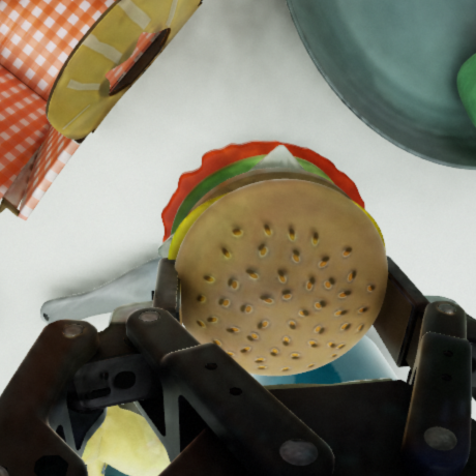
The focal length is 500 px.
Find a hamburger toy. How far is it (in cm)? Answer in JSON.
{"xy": [279, 257], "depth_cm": 13.3}
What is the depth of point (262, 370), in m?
0.154
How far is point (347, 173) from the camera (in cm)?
30.8
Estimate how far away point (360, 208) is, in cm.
14.7
